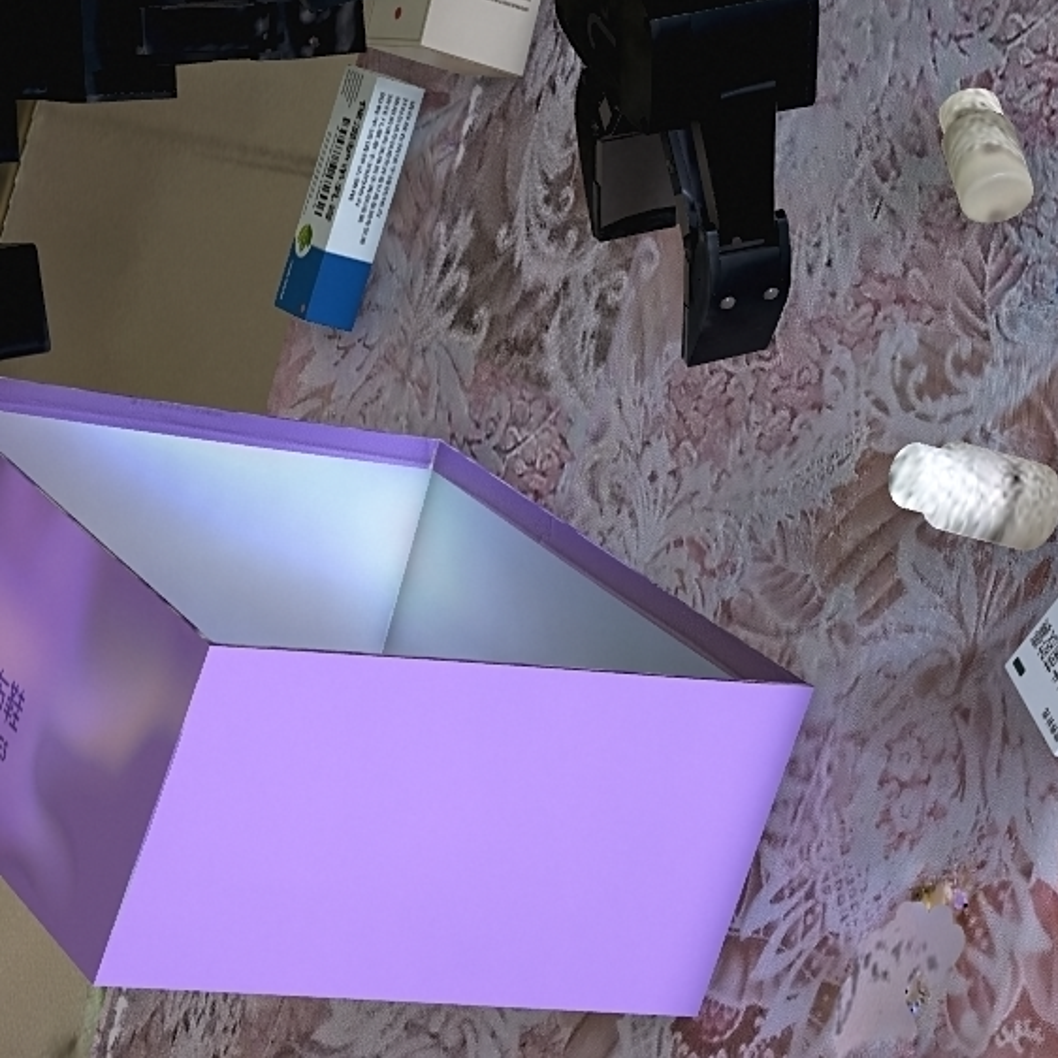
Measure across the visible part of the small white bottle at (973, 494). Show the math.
Physical size: about 3.0 cm
Edges: (963, 536), (986, 448)
Size in the image = sqrt((986 - 963)^2 + (536 - 448)^2) = 91 px
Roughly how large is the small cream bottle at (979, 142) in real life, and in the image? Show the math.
Physical size: about 4.8 cm
Edges: (962, 90), (1005, 219)
Size in the image = sqrt((1005 - 962)^2 + (219 - 90)^2) = 136 px
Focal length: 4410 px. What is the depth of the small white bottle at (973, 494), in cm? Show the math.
Depth = focal length * physical size / size in the image = 4410 * 3.0 / 91 = 145.4 cm
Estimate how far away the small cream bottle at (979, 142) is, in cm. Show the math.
Depth = focal length * physical size / size in the image = 4410 * 4.8 / 136 = 155.6 cm
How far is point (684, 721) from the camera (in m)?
1.53
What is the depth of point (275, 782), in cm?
145.6
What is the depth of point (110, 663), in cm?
148.0
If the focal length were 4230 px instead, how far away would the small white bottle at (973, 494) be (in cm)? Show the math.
Depth = focal length * physical size / size in the image = 4230 * 3.0 / 91 = 139.5 cm
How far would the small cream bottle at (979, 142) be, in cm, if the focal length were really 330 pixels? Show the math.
Depth = focal length * physical size / size in the image = 330 * 4.8 / 136 = 11.6 cm
